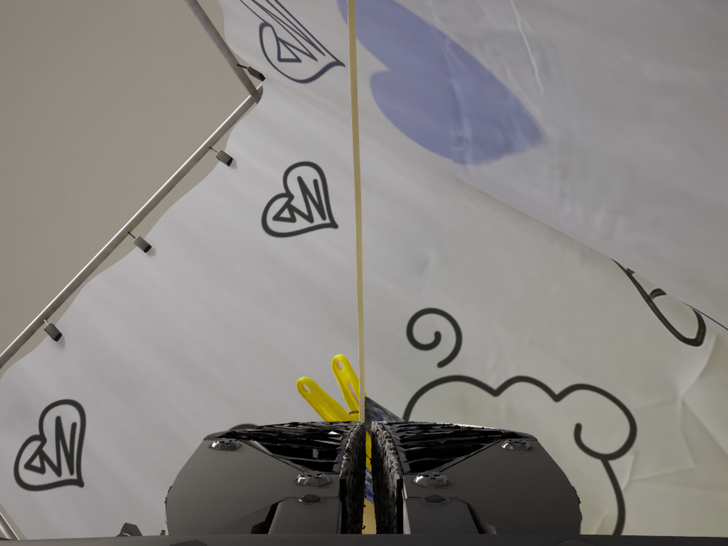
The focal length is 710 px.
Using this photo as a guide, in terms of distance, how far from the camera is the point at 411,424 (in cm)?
14.8

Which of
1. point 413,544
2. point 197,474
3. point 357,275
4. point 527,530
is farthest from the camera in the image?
point 357,275

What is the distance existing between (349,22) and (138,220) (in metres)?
0.786

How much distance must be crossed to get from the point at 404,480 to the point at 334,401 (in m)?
0.222

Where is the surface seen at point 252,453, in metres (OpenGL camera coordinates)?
(-0.018, -0.029, -0.116)

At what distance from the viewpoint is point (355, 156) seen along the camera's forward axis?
0.779 ft

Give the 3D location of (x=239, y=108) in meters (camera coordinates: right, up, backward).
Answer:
(-0.170, 0.225, -0.975)

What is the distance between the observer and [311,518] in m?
0.087

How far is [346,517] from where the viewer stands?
0.338ft

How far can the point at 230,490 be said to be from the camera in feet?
0.319

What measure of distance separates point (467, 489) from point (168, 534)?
0.130 feet

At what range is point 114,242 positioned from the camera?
933 mm

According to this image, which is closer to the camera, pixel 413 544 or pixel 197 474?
pixel 413 544

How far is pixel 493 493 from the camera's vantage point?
3.77 inches

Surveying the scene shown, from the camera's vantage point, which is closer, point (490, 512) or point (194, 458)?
point (490, 512)

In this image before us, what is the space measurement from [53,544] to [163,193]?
3.103 ft

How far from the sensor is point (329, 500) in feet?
0.305
